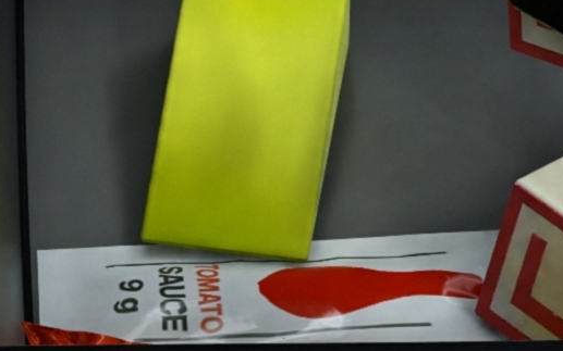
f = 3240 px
The camera sees the yellow block seen at <212, 172> at a depth of 57.3 cm.
Comparing the spot at pixel <293, 261> and the spot at pixel <24, 350>, the smaller distance from the camera belongs to the spot at pixel <24, 350>.
The image puts the spot at pixel <274, 274> at a depth of 56.2 cm.
In camera coordinates, the spot at pixel <261, 80> has a depth of 58.1 cm.
